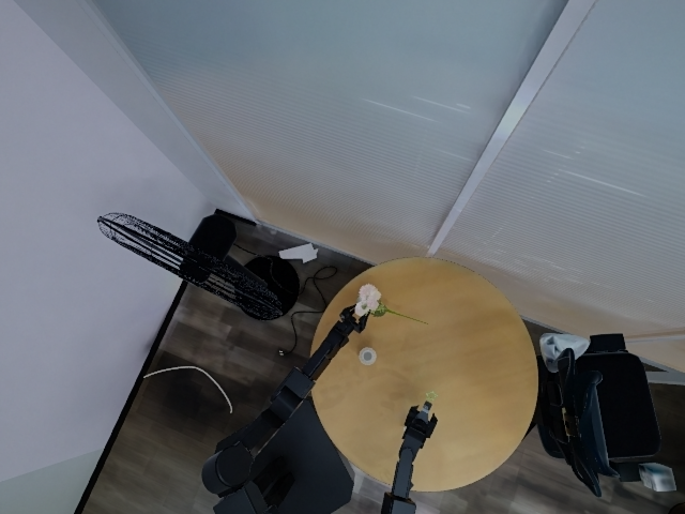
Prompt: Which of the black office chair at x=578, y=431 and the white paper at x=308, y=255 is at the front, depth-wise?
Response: the black office chair

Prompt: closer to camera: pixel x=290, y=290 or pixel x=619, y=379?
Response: pixel x=619, y=379

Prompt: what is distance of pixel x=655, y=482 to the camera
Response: 172 cm

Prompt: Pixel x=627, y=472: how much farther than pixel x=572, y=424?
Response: 36 cm

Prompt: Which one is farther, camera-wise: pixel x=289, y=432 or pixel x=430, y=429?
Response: pixel x=289, y=432

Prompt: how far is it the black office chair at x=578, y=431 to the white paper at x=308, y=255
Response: 178 cm

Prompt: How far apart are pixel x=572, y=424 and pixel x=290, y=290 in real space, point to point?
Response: 172 cm

